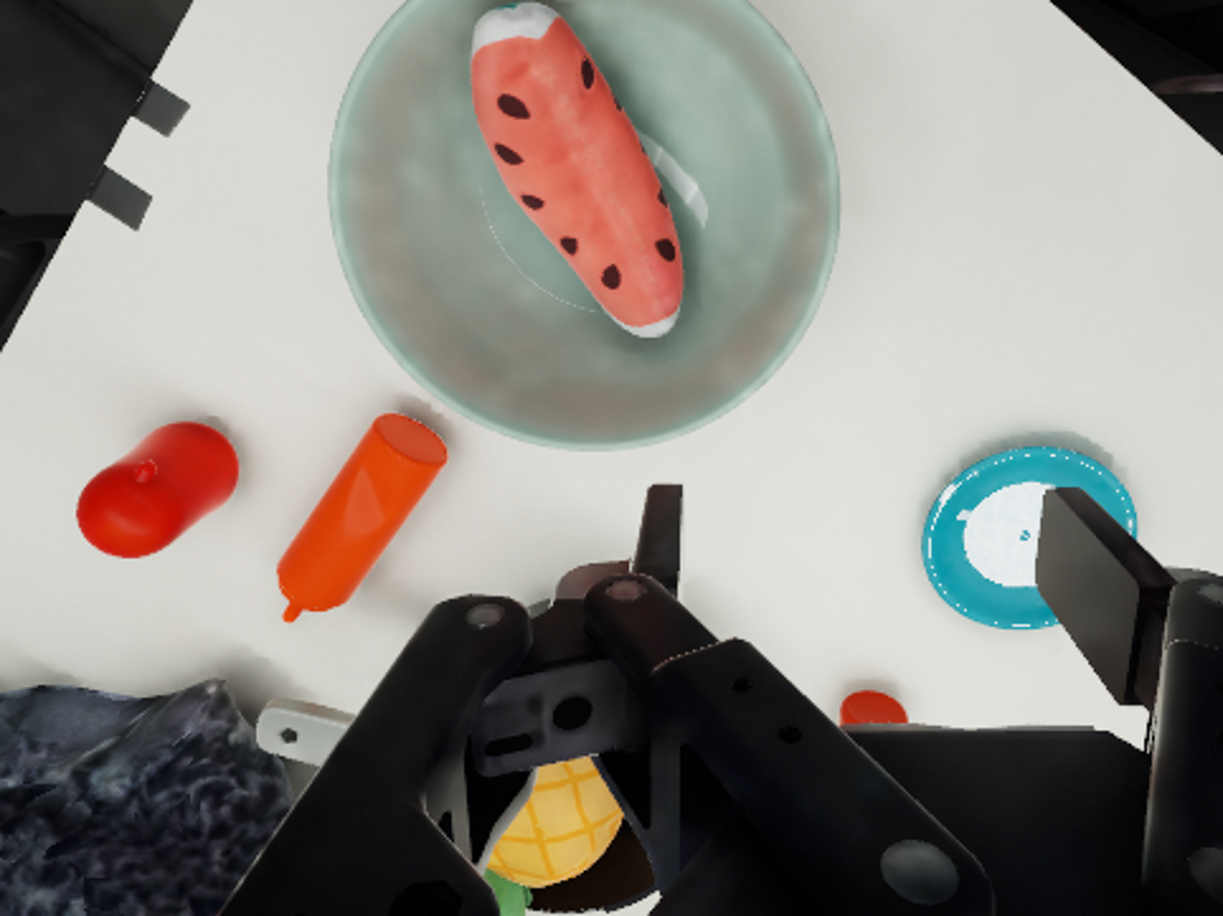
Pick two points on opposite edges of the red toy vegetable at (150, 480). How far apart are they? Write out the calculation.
Actual size ≈ 4.1 cm
Opposite edges: (129, 451), (187, 530)
Size in the image = √((187 - 129)² + (530 - 451)²) = 98 px
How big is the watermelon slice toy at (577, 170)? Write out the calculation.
Actual size ≈ 12.7 cm
Opposite edges: (484, 14), (672, 327)
Size in the image = √((672 - 484)² + (327 - 14)²) = 365 px
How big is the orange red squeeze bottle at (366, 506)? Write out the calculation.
Actual size ≈ 11.4 cm
Opposite edges: (287, 622), (422, 424)
Size in the image = √((422 - 287)² + (622 - 424)²) = 240 px
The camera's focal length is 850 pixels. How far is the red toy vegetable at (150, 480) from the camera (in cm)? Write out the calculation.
Depth = focal length · actual size / size in the image = 850 · 4.1 / 98 = 35.6 cm
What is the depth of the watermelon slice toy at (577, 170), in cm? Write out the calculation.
Depth = focal length · actual size / size in the image = 850 · 12.7 / 365 = 29.6 cm
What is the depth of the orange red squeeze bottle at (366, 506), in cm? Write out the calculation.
Depth = focal length · actual size / size in the image = 850 · 11.4 / 240 = 40.4 cm
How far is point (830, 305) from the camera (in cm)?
38.0
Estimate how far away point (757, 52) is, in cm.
27.6
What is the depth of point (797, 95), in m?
0.274
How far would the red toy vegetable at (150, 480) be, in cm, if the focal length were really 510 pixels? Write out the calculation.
Depth = focal length · actual size / size in the image = 510 · 4.1 / 98 = 21.3 cm
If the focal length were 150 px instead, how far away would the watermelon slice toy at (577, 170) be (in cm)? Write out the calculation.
Depth = focal length · actual size / size in the image = 150 · 12.7 / 365 = 5.2 cm
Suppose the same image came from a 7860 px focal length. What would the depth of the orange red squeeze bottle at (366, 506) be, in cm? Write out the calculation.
Depth = focal length · actual size / size in the image = 7860 · 11.4 / 240 = 373.4 cm
